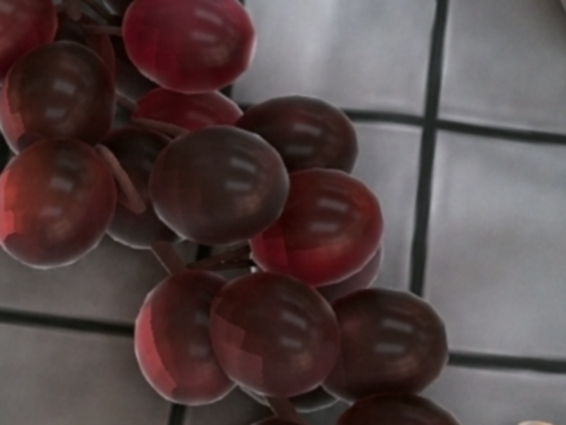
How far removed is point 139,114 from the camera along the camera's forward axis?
401 mm

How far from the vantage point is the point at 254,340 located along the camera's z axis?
35.6 centimetres

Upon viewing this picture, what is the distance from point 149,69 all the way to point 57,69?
0.062 feet

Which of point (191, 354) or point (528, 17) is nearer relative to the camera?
point (191, 354)

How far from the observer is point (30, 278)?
402mm

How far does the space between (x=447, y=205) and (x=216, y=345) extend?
0.066 meters

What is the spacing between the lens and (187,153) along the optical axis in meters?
0.363

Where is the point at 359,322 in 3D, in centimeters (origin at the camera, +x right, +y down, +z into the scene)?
(1.2, 1.7, 36.3)

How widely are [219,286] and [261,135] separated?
0.097 feet

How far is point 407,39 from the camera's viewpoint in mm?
430

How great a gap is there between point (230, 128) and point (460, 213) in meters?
0.060

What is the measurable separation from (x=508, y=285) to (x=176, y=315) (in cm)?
6.7

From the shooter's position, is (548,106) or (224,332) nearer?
(224,332)

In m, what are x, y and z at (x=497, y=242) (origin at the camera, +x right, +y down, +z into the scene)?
(0.038, 0.005, 0.405)

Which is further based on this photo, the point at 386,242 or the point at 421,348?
the point at 386,242

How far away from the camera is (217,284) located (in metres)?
0.370

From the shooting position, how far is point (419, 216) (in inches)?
16.05

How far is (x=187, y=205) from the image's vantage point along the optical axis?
0.362 metres

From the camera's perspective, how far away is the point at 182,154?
0.363 m

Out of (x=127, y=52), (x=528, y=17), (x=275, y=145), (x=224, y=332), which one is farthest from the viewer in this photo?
(x=528, y=17)

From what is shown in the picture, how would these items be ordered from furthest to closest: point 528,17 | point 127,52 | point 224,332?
1. point 528,17
2. point 127,52
3. point 224,332

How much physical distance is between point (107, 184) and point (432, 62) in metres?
0.084

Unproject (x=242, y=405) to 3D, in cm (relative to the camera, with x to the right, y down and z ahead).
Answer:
(-0.7, 3.3, 38.8)
